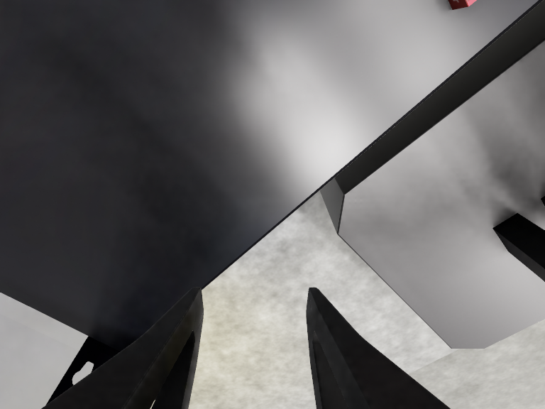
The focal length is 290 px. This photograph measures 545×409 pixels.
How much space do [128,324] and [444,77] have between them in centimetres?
27.3

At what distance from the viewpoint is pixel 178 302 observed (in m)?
0.092

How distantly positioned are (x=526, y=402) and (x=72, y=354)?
183.3 cm

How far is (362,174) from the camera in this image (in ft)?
1.759

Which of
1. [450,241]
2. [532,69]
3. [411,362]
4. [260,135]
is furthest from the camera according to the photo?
[411,362]

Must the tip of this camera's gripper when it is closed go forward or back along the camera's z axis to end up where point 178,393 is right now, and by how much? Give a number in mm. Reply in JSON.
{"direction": "back", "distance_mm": 23}

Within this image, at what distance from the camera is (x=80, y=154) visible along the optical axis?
6.63 inches

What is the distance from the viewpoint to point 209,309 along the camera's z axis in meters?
1.000

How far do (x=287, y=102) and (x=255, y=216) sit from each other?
0.073m

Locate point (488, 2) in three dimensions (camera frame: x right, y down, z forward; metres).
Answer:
(0.103, -0.096, 0.140)

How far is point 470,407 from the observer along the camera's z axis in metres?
1.329

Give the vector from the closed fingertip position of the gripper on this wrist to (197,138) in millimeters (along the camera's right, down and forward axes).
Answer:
(-36, -73, 56)

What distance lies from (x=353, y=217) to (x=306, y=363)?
2.756 ft

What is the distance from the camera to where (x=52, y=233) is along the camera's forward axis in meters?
0.193

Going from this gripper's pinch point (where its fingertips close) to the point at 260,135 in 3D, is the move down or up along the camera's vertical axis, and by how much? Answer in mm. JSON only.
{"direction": "up", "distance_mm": 74}

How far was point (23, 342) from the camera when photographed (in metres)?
0.357

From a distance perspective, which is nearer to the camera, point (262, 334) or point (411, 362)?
point (262, 334)

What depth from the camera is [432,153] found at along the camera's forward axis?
0.503 metres

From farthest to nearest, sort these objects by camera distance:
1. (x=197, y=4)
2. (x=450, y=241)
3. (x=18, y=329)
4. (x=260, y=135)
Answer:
(x=450, y=241)
(x=18, y=329)
(x=260, y=135)
(x=197, y=4)

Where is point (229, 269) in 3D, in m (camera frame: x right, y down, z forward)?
(-0.135, 0.204, 0.923)

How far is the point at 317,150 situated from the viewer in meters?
0.171

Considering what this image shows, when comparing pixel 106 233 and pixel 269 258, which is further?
pixel 269 258

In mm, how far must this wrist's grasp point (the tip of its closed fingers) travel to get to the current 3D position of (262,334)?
1050

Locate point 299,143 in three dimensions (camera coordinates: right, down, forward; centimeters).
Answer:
(1.6, -3.5, 16.9)

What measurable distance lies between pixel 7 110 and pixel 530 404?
2.002 meters

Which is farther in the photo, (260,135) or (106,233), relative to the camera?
(106,233)

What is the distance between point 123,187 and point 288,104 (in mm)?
110
